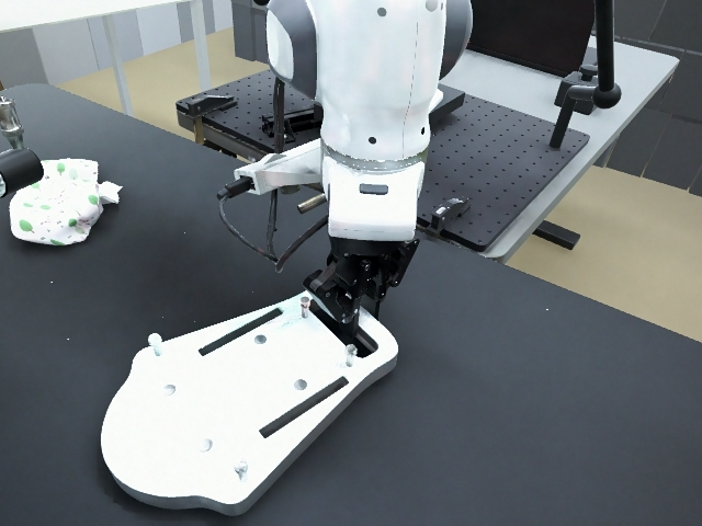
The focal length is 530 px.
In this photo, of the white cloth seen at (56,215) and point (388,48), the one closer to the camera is point (388,48).
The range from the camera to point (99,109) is 973 millimeters.
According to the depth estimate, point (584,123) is 1100 millimeters from the camera.
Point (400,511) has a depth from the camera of 442 millimeters.
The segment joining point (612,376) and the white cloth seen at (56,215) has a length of 684 millimeters.
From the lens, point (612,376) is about 569 millimeters away.
